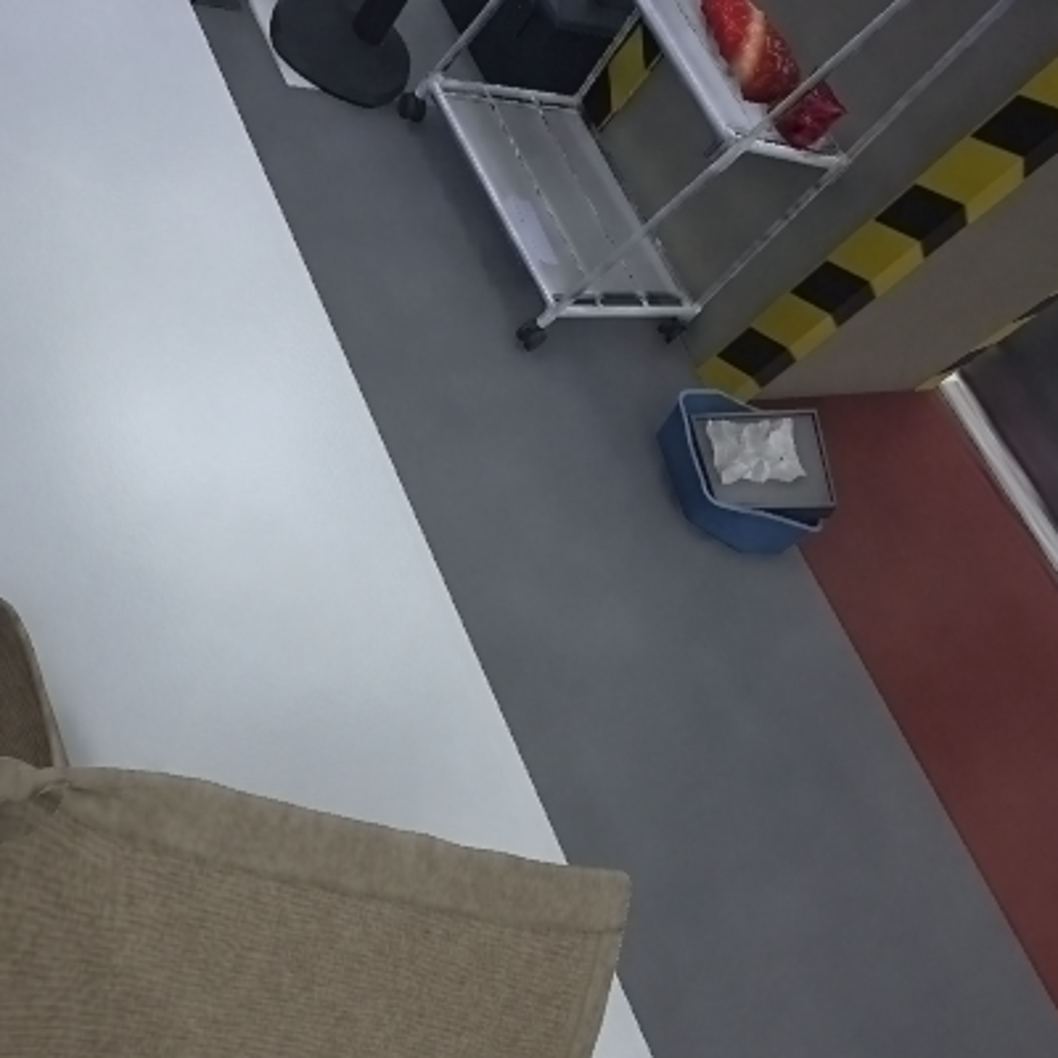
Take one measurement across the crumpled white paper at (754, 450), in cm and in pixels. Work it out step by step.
True size ~ 13.9 cm
Edge pixels: (714, 452), (792, 449)
Size in pixels = sqrt((792 - 714)**2 + (452 - 449)**2) = 78 px
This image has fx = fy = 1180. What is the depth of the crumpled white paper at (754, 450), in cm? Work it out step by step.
Depth = focal length * true size / size in pixels = 1180 * 13.9 / 78 = 210.3 cm
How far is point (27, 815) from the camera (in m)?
0.212
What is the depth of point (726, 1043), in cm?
151.6
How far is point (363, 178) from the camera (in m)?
2.059
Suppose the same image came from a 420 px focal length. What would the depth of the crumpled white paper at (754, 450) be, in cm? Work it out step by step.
Depth = focal length * true size / size in pixels = 420 * 13.9 / 78 = 74.8 cm
